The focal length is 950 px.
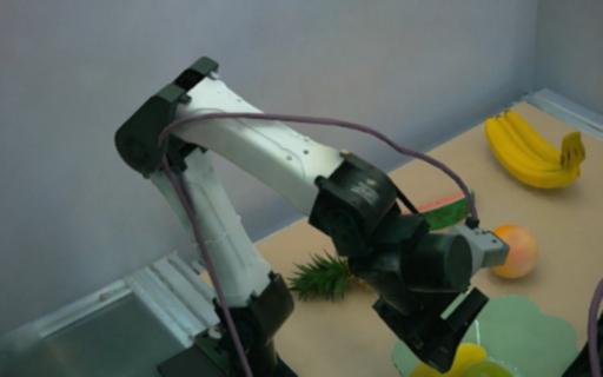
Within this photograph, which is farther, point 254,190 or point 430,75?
point 430,75

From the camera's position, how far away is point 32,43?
1.17 meters

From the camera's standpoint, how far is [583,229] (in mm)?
1439

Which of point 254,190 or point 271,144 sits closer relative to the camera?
point 271,144

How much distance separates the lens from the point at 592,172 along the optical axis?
155.0 centimetres

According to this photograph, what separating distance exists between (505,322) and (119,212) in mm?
565

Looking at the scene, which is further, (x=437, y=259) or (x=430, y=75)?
(x=430, y=75)

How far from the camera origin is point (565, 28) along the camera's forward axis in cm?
168.2

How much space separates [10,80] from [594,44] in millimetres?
993

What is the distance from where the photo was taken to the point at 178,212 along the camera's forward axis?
110.5cm

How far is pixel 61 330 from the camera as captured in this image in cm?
134.6

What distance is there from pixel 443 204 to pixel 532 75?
469 mm

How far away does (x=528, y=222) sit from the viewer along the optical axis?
1463 millimetres

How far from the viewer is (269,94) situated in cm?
143.7

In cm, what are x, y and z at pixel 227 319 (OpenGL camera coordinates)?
(-8.6, -15.3, -110.1)

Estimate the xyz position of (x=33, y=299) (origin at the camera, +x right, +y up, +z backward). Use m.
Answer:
(-0.383, -0.159, -1.351)

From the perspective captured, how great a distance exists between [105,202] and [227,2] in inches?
13.01
